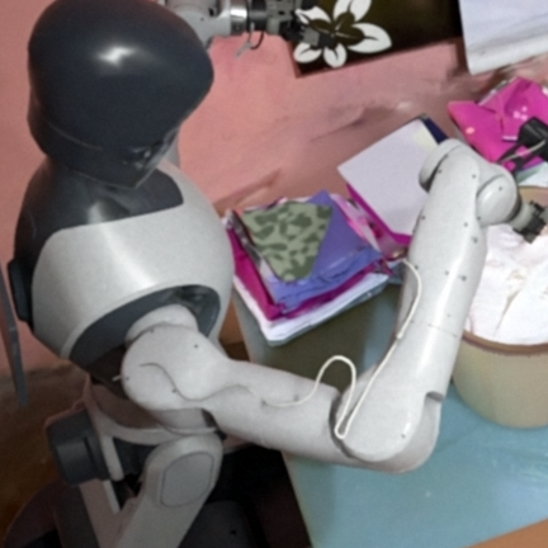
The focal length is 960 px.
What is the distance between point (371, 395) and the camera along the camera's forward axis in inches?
42.06

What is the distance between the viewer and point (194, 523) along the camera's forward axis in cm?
215.2

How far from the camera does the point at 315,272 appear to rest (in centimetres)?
169.7

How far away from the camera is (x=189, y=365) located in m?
1.174

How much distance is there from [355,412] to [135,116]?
42.0 cm

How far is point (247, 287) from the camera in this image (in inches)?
69.17

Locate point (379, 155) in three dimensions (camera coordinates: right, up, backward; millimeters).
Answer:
(196, 220, -1764)

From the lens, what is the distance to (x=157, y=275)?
4.065ft

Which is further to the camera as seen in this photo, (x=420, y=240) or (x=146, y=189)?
(x=146, y=189)

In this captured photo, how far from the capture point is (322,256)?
1.714 metres

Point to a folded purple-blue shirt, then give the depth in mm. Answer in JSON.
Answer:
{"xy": [339, 241], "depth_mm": 1730}

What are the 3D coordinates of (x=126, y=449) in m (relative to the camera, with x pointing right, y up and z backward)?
(-0.250, -0.300, -1.662)

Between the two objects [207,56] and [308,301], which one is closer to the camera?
[207,56]

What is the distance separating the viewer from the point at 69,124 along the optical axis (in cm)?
110.8

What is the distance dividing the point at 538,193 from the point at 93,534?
3.496 feet

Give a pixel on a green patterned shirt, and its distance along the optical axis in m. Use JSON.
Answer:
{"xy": [268, 231], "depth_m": 1.753}

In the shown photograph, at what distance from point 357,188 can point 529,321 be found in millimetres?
443

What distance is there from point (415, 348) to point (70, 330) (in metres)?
0.458
